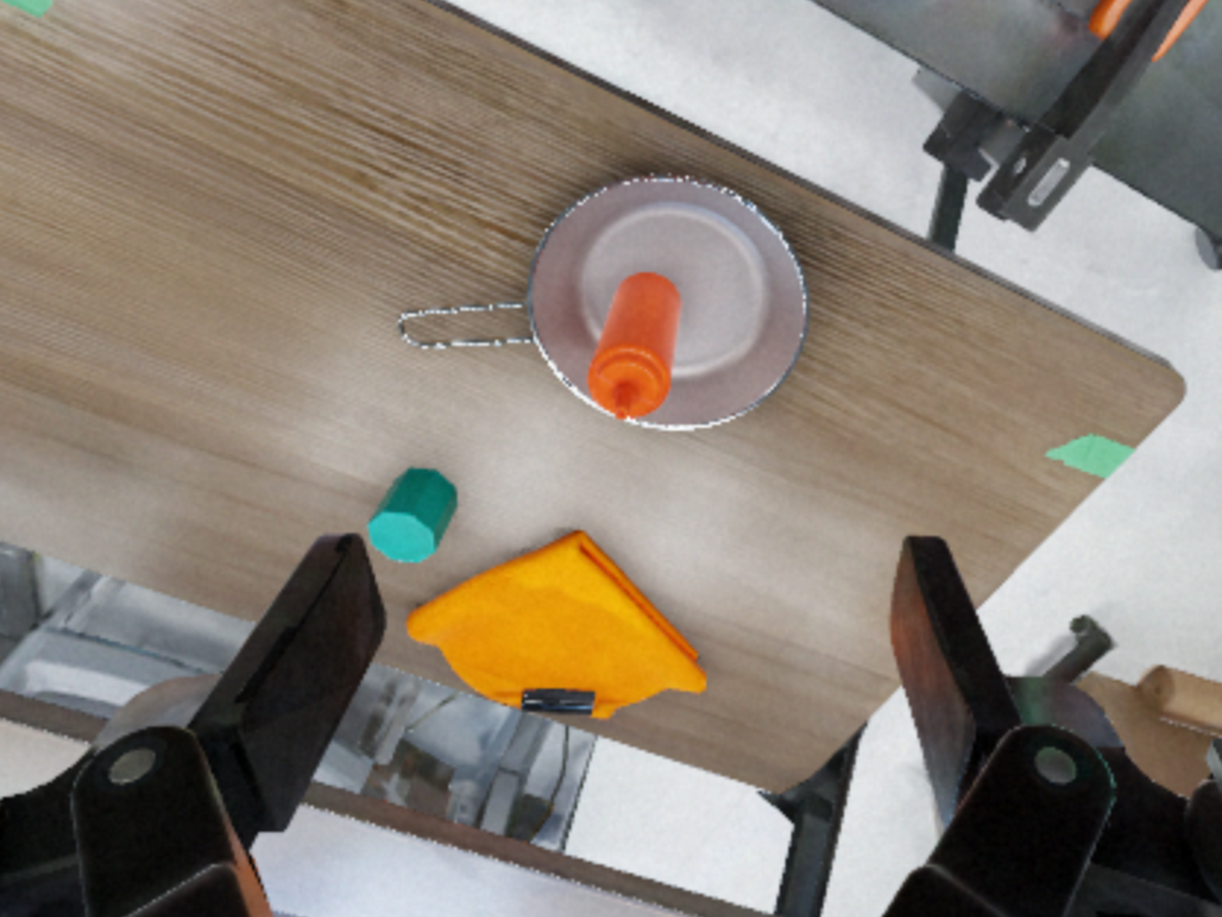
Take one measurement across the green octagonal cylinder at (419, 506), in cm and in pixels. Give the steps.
Real size ≈ 5.3 cm
Opposite edges: (389, 556), (440, 474)
Size in the image = √((440 − 389)² + (556 − 474)²) = 97 px
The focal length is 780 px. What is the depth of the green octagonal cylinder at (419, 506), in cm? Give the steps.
Distance = focal length × real size ÷ size in the image = 780 × 5.3 ÷ 97 = 42.6 cm
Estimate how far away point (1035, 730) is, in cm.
8.8
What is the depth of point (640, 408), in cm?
32.4
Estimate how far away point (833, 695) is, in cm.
56.6
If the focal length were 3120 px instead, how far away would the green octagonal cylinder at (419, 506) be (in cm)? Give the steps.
Distance = focal length × real size ÷ size in the image = 3120 × 5.3 ÷ 97 = 170.5 cm
